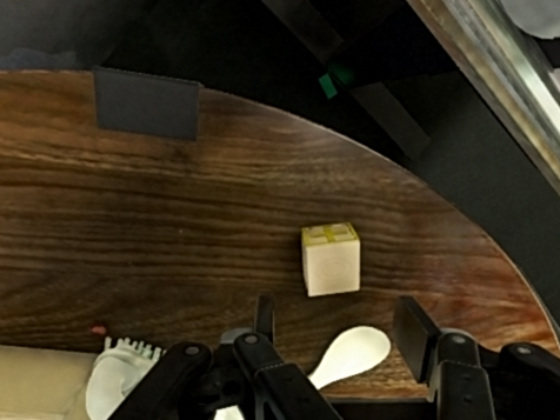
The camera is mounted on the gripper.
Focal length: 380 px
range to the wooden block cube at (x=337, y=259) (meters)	0.208
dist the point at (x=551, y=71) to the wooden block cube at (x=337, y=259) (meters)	0.380
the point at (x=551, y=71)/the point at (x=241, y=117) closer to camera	point at (x=241, y=117)
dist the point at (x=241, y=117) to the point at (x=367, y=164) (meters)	0.074
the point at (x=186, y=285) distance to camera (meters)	0.237
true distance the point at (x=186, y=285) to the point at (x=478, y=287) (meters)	0.194
